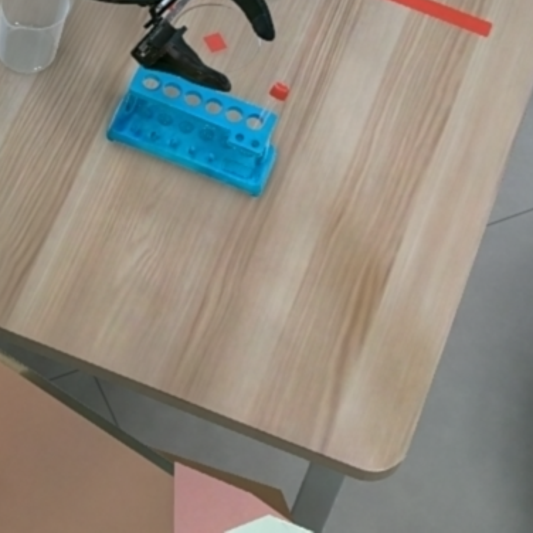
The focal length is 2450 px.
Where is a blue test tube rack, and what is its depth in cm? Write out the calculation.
Pixel: (165, 121)
Edges: (121, 99), (274, 159)
Span in pixels = √((274 - 121)² + (159 - 99)²) = 164 px
True span ≈ 16.6 cm
Depth = focal length · true span / span in pixels = 2450 · 16.6 / 164 = 248.0 cm
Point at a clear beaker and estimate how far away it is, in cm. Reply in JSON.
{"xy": [17, 46], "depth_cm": 247.2}
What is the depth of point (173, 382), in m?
2.356
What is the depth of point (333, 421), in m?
2.358
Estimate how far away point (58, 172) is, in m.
2.460
